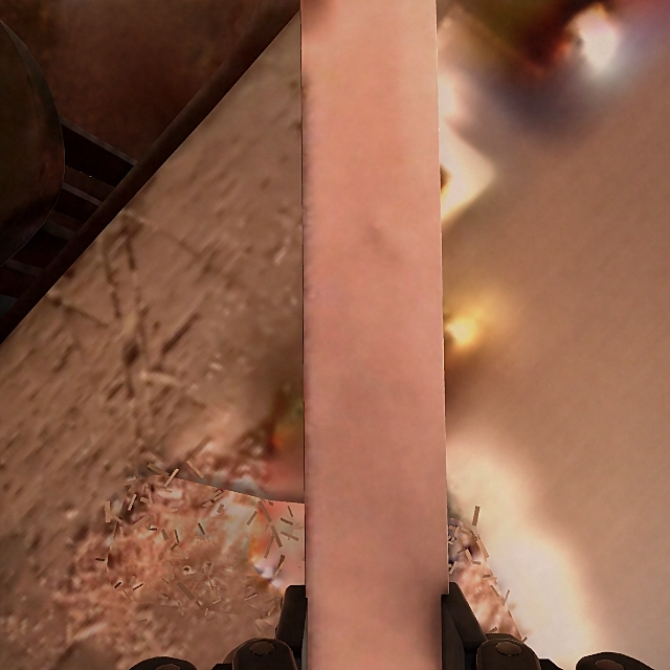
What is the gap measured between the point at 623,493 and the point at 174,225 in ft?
0.73

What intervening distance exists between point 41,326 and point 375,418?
0.545 ft

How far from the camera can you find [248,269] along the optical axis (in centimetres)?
24.2

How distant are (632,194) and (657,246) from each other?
2.5 centimetres

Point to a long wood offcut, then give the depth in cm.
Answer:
(371, 474), 15.1 cm

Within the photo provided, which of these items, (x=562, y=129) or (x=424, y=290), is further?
(x=562, y=129)

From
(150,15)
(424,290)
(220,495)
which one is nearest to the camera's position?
(424,290)

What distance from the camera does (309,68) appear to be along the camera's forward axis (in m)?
0.16

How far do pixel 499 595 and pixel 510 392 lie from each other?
85mm

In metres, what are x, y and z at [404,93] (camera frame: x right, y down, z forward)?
(0.020, -0.069, 0.160)

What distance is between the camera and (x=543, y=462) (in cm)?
23.8

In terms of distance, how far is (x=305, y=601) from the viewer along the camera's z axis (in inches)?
5.75

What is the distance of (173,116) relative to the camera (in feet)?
3.03

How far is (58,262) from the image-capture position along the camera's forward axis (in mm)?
290

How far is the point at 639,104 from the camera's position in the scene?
242mm

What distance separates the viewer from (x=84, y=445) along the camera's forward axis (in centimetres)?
24.0

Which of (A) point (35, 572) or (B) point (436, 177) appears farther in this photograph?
(A) point (35, 572)

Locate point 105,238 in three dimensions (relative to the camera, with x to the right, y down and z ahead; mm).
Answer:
(-100, -42, 242)
